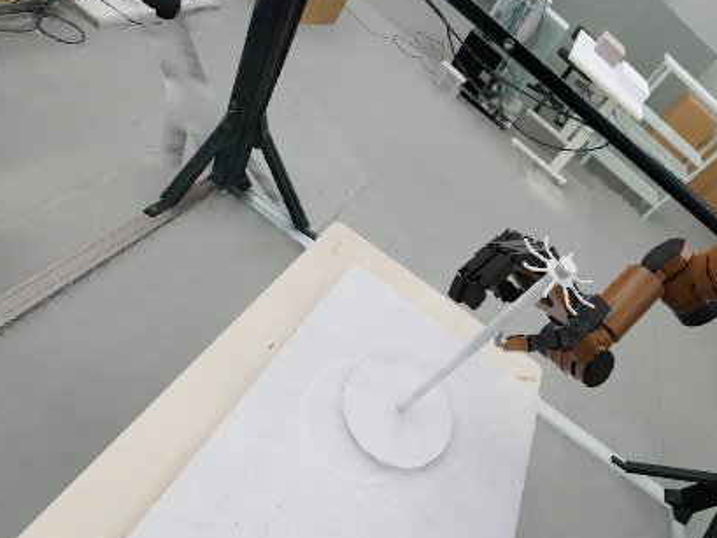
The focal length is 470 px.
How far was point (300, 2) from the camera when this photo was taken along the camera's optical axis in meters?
1.434

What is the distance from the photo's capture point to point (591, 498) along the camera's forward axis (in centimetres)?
158.3

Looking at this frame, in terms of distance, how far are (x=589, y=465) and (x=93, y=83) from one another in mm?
2329

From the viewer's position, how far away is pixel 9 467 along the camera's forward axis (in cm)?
113.0

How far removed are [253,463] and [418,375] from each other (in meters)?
0.318

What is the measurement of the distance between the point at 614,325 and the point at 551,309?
0.645 ft

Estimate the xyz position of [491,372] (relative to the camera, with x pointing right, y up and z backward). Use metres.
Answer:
(0.294, -0.225, -0.937)

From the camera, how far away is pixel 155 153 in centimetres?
185.6

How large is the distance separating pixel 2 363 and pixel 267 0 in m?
1.099

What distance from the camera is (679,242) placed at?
77.9cm

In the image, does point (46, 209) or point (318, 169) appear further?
point (318, 169)

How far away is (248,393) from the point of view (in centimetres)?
72.8

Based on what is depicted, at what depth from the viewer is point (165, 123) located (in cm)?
197.2

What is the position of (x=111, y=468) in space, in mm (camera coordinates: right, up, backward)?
(-281, -248, -630)

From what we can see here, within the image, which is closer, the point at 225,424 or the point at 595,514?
the point at 225,424

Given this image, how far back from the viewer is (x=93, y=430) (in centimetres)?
122.2

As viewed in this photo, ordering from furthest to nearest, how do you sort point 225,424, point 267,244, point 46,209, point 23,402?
point 267,244, point 46,209, point 23,402, point 225,424
